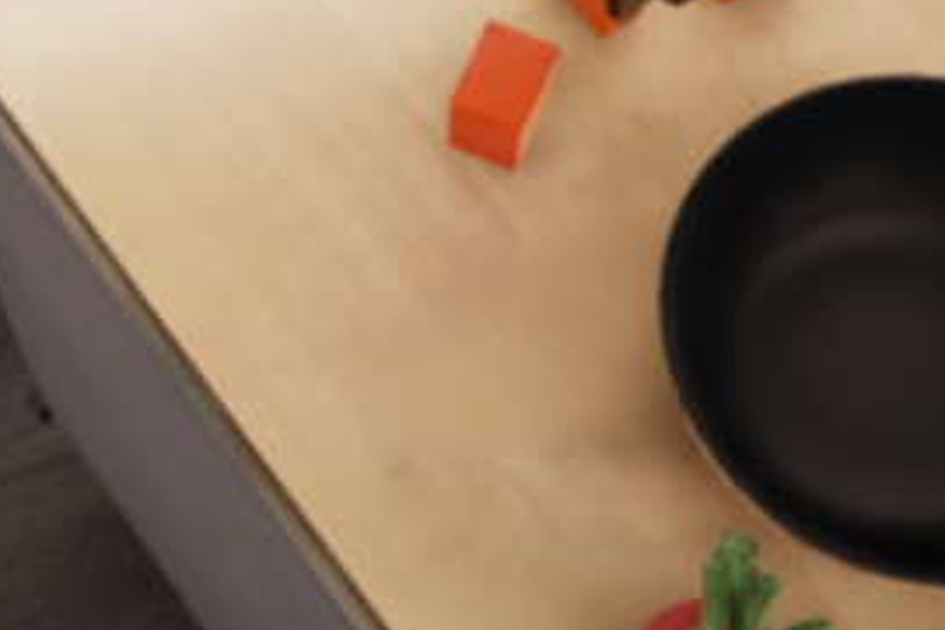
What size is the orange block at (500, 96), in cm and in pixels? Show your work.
True size ≈ 4.8 cm
Edge pixels: (476, 156), (525, 35)
Size in the image = sqrt((525 - 476)^2 + (156 - 35)^2) = 131 px
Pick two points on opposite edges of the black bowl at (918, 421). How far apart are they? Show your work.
True size ≈ 16.7 cm
Edge pixels: (936, 77), (936, 590)
Size in the image = 590 - 77 = 513 px
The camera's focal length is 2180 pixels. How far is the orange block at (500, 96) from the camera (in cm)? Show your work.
Depth = focal length * true size / size in the image = 2180 * 4.8 / 131 = 79.9 cm
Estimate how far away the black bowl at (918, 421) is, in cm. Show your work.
Depth = focal length * true size / size in the image = 2180 * 16.7 / 513 = 71.0 cm
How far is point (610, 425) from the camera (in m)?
0.745
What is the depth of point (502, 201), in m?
0.785
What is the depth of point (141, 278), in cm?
77.9
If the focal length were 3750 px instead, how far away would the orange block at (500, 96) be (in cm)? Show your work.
Depth = focal length * true size / size in the image = 3750 * 4.8 / 131 = 137.4 cm
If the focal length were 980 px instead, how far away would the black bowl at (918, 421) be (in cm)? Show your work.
Depth = focal length * true size / size in the image = 980 * 16.7 / 513 = 31.9 cm
